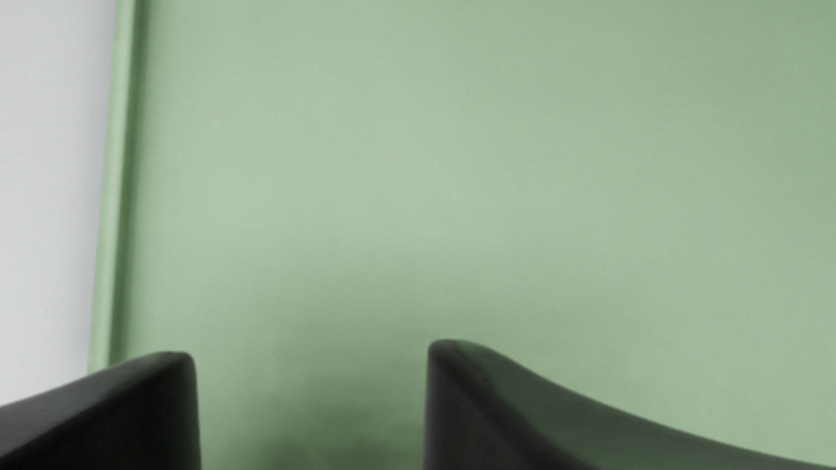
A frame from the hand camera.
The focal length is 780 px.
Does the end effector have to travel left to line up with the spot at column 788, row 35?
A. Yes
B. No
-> B
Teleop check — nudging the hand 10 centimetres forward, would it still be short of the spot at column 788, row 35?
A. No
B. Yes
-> B
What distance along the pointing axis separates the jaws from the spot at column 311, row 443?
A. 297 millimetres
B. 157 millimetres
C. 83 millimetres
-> C
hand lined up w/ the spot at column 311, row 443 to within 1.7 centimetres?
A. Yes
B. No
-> B
